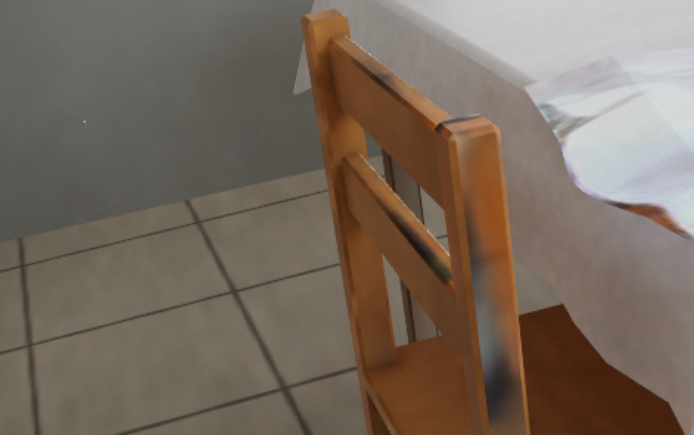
From point column 621, row 183, how far is point column 544, row 379? I need it in millimetres.
=> 390 mm
Depth of point column 596, row 124 from the viewer? I need it in millimetres.
=> 846 mm
I'd like the distance from the camera to point column 640, row 198. I need it in millimetres.
=> 721 mm
Looking at this photo, what's the depth of point column 544, row 379? I need it in millimetres.
=> 1094 mm
